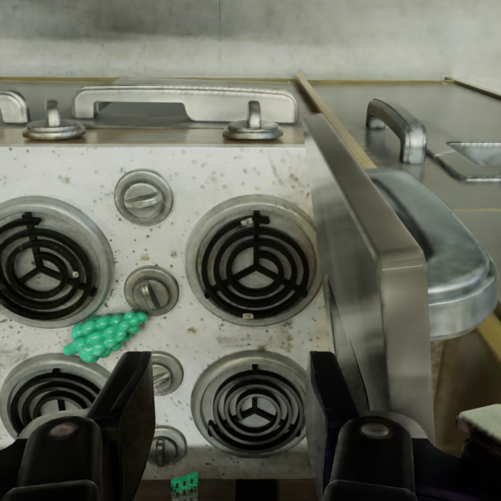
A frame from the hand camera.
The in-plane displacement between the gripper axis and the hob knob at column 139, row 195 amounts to 93 millimeters to the left and 5 millimeters up.
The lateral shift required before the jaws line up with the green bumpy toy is 142 millimeters to the left.
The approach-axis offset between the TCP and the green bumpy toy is 380 millimeters.
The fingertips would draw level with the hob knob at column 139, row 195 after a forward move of 376 millimeters.
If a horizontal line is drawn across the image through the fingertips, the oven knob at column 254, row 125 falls above it.
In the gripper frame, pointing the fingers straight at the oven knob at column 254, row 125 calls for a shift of 8 millimeters to the right and 67 millimeters up.
